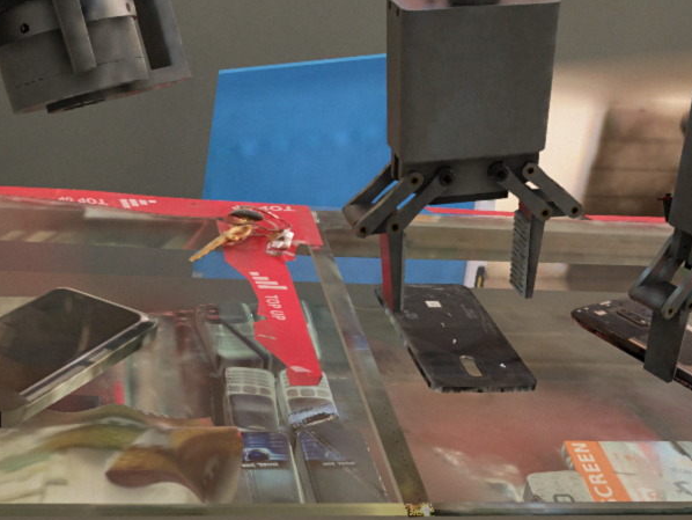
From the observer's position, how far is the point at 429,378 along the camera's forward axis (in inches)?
33.77

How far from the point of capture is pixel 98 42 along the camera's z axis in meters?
0.537

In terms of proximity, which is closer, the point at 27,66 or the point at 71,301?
the point at 27,66

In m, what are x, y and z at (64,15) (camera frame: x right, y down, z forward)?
(-0.112, -0.097, 0.517)

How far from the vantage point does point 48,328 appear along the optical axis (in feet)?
2.782

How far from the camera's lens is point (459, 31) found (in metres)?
0.752

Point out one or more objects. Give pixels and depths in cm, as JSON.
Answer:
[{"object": "black phone back cover", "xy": [471, 324], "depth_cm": 94.1}]

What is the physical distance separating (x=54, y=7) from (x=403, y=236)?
0.337 m

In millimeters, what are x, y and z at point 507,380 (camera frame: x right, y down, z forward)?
(108, 81, 869)

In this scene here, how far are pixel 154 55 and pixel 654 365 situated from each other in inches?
18.49

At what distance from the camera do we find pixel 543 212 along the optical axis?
2.705 ft

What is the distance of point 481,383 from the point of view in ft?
2.822

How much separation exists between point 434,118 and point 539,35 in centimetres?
7.8

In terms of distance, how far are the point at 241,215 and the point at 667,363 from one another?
1.205 feet

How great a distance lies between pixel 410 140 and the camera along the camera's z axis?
775 millimetres

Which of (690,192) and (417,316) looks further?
(417,316)

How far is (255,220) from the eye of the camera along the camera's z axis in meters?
1.066

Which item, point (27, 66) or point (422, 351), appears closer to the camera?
point (27, 66)
